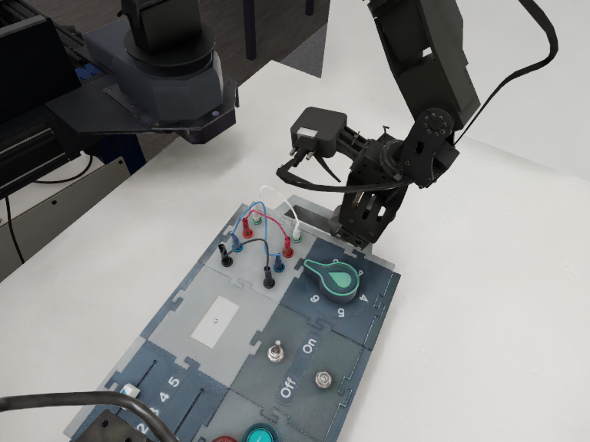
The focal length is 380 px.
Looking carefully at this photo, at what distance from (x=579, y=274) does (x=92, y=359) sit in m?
0.680

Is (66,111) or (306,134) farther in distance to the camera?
(66,111)

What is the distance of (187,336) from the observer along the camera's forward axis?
0.389 metres

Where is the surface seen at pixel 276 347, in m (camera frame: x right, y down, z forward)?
(-0.019, 0.125, 0.370)

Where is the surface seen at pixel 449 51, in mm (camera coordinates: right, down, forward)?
(118, -129, 285)

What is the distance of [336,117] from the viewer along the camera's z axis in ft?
1.274

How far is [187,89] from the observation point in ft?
1.687

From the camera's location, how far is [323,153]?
0.382 meters

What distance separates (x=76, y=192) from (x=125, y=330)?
36.0 centimetres

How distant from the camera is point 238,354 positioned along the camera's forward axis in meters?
0.381

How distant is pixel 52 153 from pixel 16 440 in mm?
420

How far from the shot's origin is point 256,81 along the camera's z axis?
0.806 metres

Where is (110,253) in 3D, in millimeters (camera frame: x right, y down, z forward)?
(-266, 47, 541)

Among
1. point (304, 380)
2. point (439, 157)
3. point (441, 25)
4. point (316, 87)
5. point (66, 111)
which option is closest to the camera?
point (441, 25)

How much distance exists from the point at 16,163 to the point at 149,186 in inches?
8.18

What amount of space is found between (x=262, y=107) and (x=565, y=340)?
0.627 metres

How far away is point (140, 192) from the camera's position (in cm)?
61.1

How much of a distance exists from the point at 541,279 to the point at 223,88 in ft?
1.844

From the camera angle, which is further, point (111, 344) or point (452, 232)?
point (452, 232)

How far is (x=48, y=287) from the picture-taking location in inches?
19.93

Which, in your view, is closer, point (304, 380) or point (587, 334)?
point (304, 380)

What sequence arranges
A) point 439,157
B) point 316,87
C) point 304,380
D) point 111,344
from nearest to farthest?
point 439,157
point 304,380
point 111,344
point 316,87

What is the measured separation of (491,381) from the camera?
1.508ft
